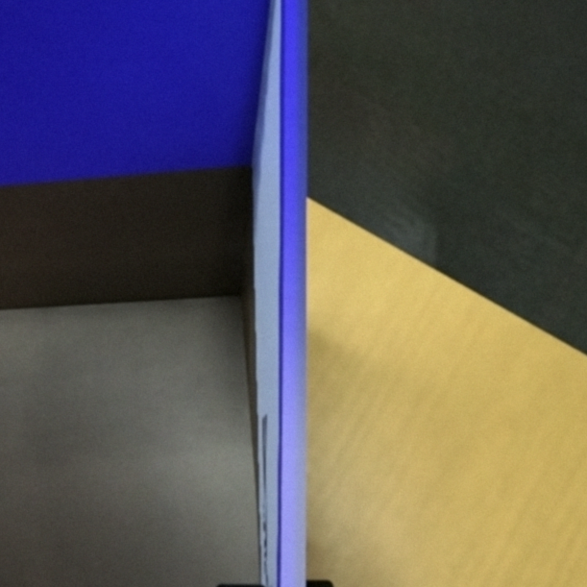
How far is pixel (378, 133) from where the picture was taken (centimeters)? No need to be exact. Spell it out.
one hundred seventeen centimetres
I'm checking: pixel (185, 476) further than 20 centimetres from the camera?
yes
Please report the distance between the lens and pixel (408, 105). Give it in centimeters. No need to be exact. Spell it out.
one hundred eighteen centimetres
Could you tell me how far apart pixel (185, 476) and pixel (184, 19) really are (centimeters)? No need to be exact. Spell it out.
twenty-two centimetres
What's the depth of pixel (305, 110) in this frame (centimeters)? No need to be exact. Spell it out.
eight centimetres
